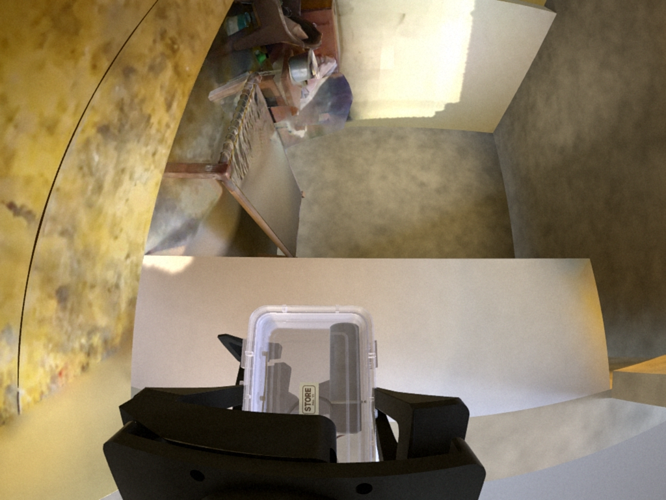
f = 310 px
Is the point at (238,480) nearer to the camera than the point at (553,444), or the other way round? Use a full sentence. Looking at the point at (553,444) and the point at (238,480), what sits nearer the lens is the point at (238,480).
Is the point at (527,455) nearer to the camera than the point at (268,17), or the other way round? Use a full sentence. Looking at the point at (268,17) and the point at (527,455), what sits nearer the lens is the point at (527,455).
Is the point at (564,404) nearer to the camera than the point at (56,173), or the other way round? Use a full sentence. Looking at the point at (56,173) and the point at (564,404), what sits nearer the lens is the point at (56,173).
